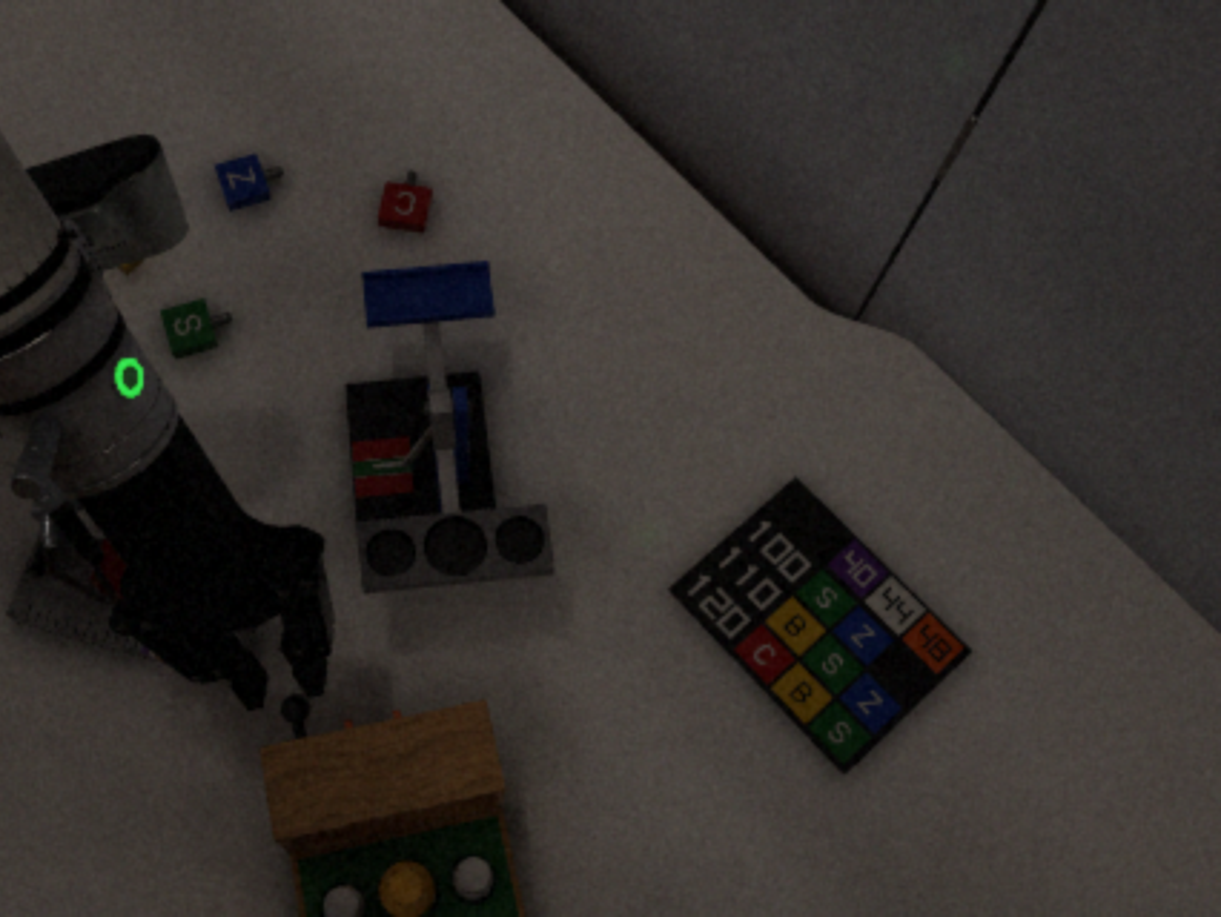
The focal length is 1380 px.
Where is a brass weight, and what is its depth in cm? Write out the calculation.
Location: (396, 892)
Edges: (378, 888), (434, 888)
Apparent span = 434 − 378 = 56 px
True span ≈ 2.4 cm
Depth = focal length × true span / apparent span = 1380 × 2.4 / 56 = 59.1 cm
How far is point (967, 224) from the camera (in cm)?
64.7
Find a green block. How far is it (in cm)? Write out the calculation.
Location: (182, 319)
Edges: (166, 335), (231, 316)
Apparent span = √((231 − 166)² + (335 − 316)²) = 68 px
True span ≈ 3.5 cm
Depth = focal length × true span / apparent span = 1380 × 3.5 / 68 = 71.0 cm
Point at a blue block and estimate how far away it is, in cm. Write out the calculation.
Location: (236, 187)
Edges: (220, 188), (283, 170)
Apparent span = √((283 − 220)² + (188 − 170)²) = 66 px
True span ≈ 3.6 cm
Depth = focal length × true span / apparent span = 1380 × 3.6 / 66 = 75.3 cm
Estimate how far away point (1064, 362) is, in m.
0.650
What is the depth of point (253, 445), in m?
0.709
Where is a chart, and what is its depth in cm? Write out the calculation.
Location: (826, 600)
Edges: (734, 530), (908, 713)
Apparent span = √((908 − 734)² + (713 − 530)²) = 253 px
True span ≈ 12.0 cm
Depth = focal length × true span / apparent span = 1380 × 12.0 / 253 = 65.5 cm
